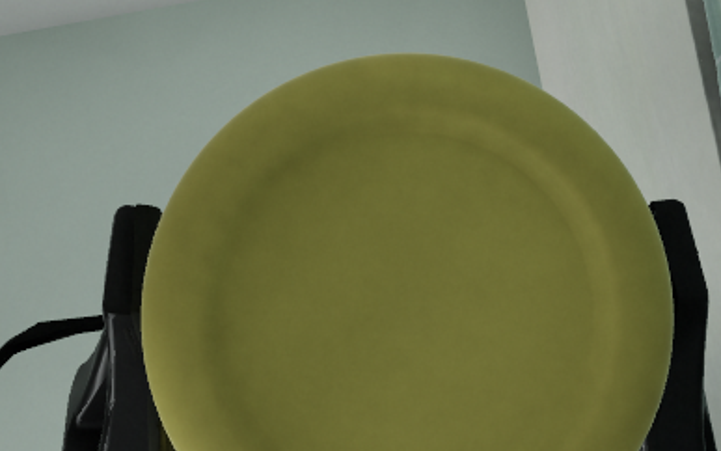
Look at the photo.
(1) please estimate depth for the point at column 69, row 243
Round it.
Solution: roughly 141 centimeters
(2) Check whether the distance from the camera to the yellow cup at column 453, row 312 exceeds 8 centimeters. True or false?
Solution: true
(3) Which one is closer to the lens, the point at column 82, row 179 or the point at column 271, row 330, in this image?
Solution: the point at column 271, row 330
